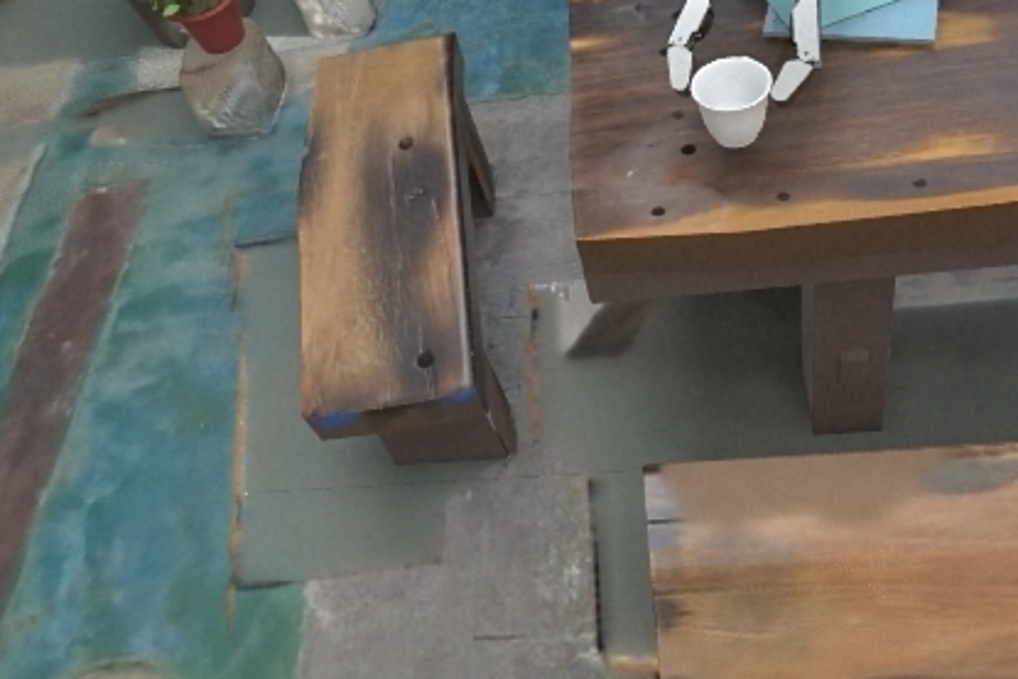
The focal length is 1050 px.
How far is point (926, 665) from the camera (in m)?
1.182
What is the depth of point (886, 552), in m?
1.266
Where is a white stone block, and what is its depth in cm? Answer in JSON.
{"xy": [334, 3], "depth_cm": 262.2}
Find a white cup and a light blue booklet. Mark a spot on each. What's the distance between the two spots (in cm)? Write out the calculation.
White cup: at (737, 123), depth ~ 119.8 cm
Light blue booklet: at (903, 18), depth ~ 136.7 cm
Offset across the image ~ 29.8 cm
Depth offset = 136.7 - 119.8 = 16.9 cm
Straight-line distance = sqrt(offset across the image**2 + depth offset**2) = sqrt(29.8**2 + 16.9**2) = 34.3 cm
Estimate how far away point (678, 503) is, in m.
1.360
